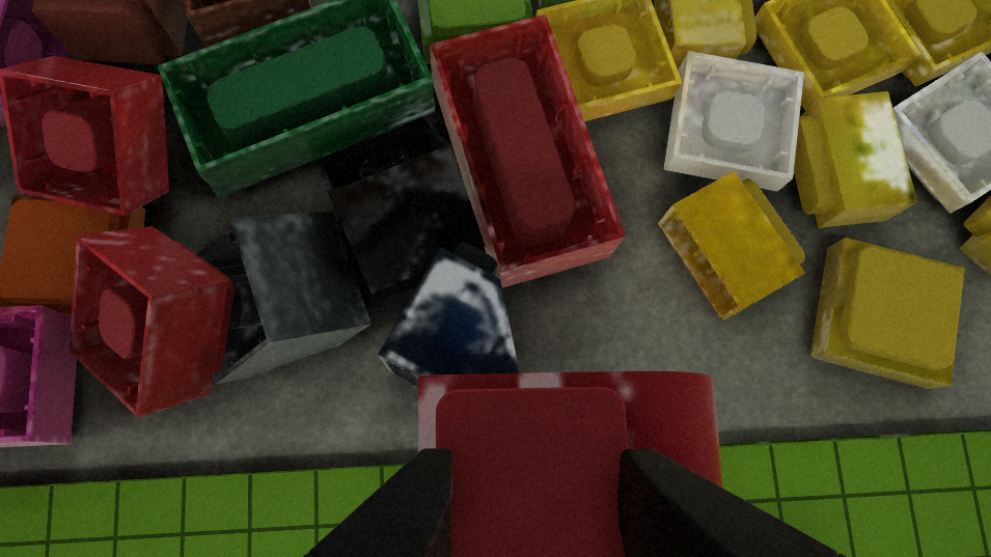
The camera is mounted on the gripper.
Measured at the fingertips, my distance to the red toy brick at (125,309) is eleven centimetres.
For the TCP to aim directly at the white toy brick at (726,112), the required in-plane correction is six centimetres right and four centimetres up.
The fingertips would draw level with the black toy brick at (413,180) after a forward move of nine centimetres.
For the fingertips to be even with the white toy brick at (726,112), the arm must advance twelve centimetres.
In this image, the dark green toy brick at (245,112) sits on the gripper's left.
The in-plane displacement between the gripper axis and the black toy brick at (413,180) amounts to two centimetres left and three centimetres up.
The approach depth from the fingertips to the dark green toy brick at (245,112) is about eleven centimetres.
